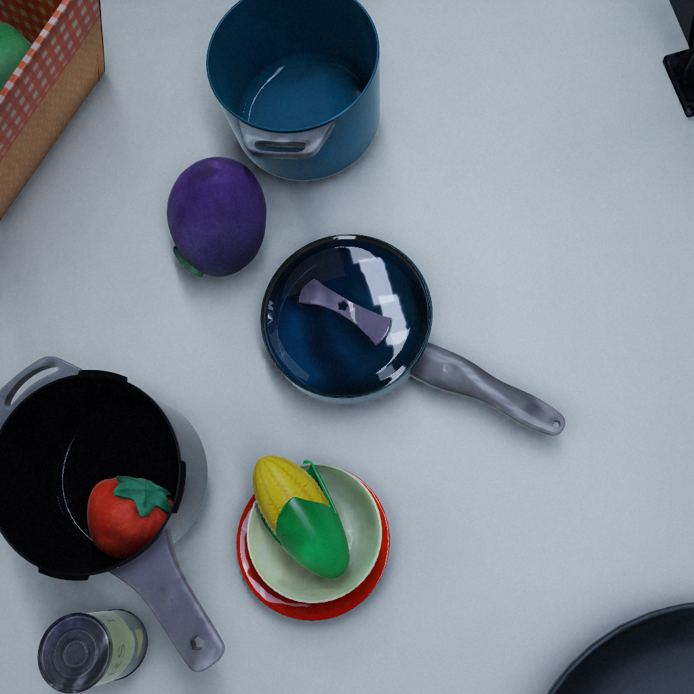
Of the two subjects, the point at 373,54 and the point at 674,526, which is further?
the point at 373,54

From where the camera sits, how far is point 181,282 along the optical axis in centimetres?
58.9

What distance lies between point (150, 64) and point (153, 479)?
0.323 metres

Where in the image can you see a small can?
(99, 648)

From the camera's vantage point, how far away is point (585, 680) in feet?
1.599

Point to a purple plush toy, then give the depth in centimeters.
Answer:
(208, 193), 53.3 centimeters

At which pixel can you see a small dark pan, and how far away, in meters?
(436,371), 0.529 meters

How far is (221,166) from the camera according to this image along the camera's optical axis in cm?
54.2

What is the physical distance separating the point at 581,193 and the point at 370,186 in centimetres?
14.9

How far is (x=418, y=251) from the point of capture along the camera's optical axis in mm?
579

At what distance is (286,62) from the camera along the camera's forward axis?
625mm

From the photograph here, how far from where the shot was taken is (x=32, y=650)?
530mm

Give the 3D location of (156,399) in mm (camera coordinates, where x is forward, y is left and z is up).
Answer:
(487, 113, -31)

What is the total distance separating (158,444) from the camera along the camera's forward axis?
0.548 meters

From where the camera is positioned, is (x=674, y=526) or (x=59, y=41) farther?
(x=59, y=41)

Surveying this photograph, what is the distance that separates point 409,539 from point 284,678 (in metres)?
0.114

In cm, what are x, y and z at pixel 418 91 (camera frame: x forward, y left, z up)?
(61.2, -5.3, 19.0)

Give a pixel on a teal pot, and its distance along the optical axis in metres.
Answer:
[291,65], 0.626 metres

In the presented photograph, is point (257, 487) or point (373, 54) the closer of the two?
point (257, 487)

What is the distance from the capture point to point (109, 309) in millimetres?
589

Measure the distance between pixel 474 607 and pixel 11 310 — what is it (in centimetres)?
38.2
